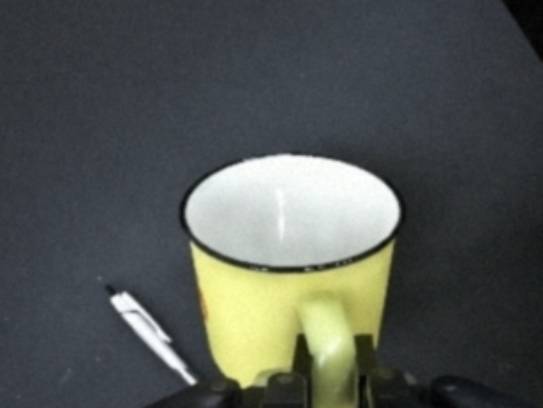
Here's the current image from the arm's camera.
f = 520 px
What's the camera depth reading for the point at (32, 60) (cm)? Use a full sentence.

The distance from the camera to the point at (32, 60) is 35 centimetres.

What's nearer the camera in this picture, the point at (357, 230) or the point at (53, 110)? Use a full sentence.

Checking the point at (357, 230) against the point at (53, 110), the one with less depth is the point at (357, 230).

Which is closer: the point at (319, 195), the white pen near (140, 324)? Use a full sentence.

Of the point at (319, 195) and the white pen near (140, 324), the camera is closer to the point at (319, 195).

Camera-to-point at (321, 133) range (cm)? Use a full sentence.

The range from the camera to the point at (321, 133) is 32 centimetres.

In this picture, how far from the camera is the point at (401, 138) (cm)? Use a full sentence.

The z-distance from the camera to the point at (401, 138) is 31 centimetres.

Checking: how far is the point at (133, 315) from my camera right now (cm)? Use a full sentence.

Measured from the camera, the point at (133, 315) is 32 centimetres away.

